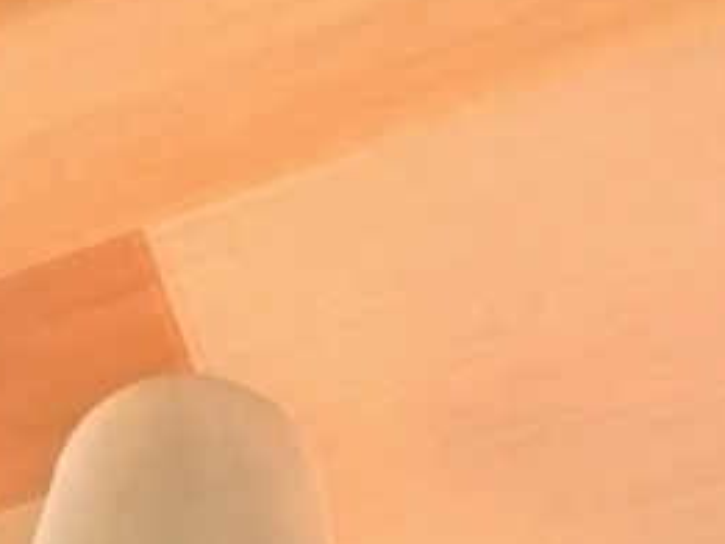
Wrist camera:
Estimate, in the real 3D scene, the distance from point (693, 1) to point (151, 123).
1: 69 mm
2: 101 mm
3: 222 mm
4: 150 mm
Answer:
1
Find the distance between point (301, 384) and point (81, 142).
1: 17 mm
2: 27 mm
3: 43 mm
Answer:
3
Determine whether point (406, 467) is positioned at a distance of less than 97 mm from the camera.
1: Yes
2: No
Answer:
2
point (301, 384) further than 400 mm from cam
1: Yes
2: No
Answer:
2
